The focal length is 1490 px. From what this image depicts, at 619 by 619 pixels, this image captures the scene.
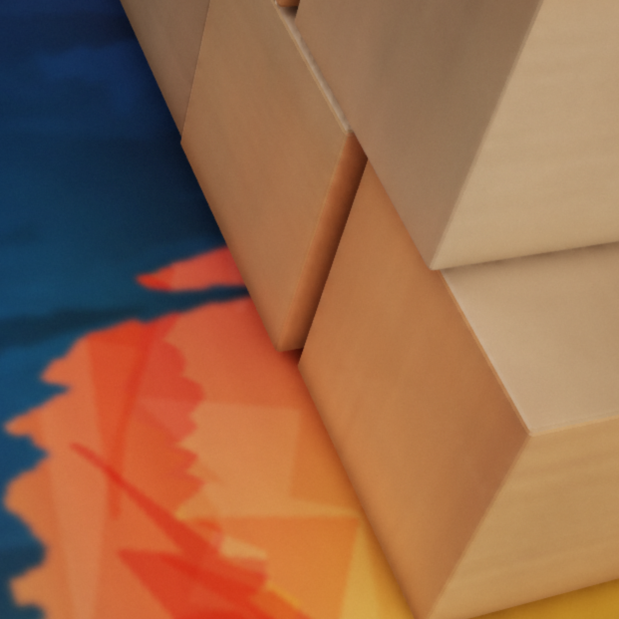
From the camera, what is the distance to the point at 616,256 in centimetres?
24.3

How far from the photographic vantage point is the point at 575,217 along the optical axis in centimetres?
23.4

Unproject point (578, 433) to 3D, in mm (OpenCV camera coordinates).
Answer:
(40, 18, 220)

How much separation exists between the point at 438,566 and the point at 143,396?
6.6 centimetres

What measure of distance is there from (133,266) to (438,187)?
9.3 cm

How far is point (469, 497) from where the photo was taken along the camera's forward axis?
23.4 cm

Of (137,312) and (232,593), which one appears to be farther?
(137,312)

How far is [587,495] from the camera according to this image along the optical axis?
23.9 cm

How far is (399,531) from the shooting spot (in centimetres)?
26.0

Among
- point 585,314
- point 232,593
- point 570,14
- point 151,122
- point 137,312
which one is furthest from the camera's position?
point 151,122

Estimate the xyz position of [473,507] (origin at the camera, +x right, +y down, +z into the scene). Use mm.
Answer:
(26, 31, 234)

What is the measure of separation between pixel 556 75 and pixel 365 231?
5.8 cm

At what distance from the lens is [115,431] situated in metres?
0.27

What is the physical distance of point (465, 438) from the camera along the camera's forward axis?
9.15 inches

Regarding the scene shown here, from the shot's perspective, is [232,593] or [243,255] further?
[243,255]

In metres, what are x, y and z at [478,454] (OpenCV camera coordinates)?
(0.026, 0.022, 0.229)

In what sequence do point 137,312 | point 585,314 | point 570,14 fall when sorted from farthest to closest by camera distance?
point 137,312 > point 585,314 > point 570,14

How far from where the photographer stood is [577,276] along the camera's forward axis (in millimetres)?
238

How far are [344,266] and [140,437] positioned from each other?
0.05m

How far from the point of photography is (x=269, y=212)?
28.4 centimetres

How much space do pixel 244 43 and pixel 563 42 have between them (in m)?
0.10

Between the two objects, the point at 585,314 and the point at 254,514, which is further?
the point at 254,514

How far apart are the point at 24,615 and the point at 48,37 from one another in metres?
0.15
